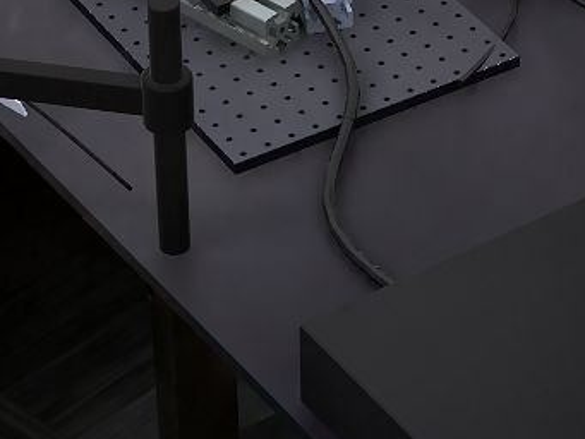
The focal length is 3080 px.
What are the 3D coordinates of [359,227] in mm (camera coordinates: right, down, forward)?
(59, 7, 2705)

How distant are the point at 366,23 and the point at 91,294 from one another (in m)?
1.112

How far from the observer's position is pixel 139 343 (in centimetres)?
387.2

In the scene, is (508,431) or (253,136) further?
(253,136)

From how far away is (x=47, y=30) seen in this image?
9.686 ft

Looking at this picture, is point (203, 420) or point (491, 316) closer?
point (491, 316)

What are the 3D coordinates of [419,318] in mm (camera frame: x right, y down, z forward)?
(102, 80, 2484)

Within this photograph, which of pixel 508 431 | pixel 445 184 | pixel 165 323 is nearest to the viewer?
pixel 508 431

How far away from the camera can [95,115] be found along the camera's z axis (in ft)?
9.328

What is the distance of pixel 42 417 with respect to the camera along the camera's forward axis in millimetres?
3766

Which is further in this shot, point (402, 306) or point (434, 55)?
point (434, 55)

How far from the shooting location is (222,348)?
258.9 cm

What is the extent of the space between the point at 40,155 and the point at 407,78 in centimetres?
34.8

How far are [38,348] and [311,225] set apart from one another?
121.6 cm

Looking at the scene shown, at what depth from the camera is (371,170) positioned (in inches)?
108.93

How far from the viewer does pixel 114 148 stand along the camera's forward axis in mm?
2804

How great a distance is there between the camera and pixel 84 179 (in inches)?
109.04

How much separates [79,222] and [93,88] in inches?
58.43

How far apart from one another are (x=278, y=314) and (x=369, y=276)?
0.088 m

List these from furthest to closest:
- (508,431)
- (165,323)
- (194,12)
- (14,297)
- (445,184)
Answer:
(14,297) > (165,323) > (194,12) > (445,184) > (508,431)

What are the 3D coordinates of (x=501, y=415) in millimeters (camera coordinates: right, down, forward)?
(163, 153, 2394)

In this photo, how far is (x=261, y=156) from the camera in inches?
109.14

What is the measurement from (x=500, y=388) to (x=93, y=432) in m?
1.392
